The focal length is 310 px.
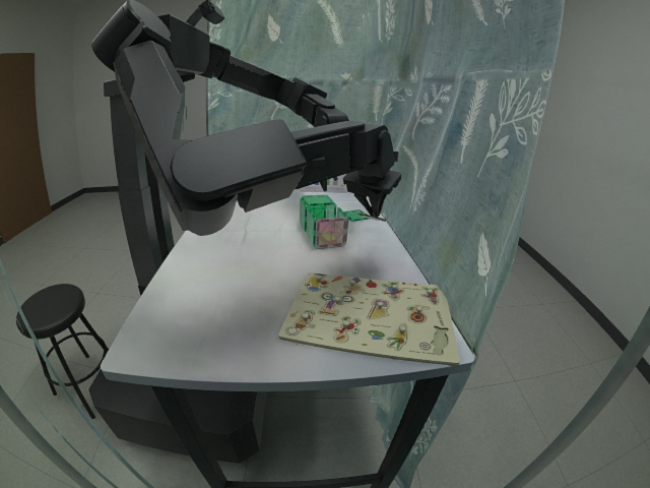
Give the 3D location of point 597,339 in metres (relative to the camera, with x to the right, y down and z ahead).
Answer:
(1.754, 0.611, 1.420)

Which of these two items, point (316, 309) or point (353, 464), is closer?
point (316, 309)

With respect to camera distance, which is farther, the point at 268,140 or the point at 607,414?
the point at 607,414

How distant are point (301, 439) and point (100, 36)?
51.00 inches

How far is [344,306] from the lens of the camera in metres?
0.558

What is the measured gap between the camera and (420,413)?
54.7 cm

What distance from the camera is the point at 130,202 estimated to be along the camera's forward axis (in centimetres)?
69.3

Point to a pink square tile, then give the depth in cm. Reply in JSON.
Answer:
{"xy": [335, 227], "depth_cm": 75.0}

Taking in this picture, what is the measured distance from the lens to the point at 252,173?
1.178ft

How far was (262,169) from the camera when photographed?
366 mm

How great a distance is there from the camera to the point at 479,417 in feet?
3.509

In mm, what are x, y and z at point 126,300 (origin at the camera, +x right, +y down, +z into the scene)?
(-1222, 347, 1650)

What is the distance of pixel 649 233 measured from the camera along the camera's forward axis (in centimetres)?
116.2

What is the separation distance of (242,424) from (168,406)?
0.416 metres

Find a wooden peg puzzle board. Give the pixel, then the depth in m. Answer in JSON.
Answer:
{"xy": [436, 343], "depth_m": 0.478}

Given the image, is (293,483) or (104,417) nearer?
(293,483)

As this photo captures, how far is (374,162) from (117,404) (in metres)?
1.038

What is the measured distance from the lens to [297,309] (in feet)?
1.782

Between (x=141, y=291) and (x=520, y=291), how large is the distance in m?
2.255
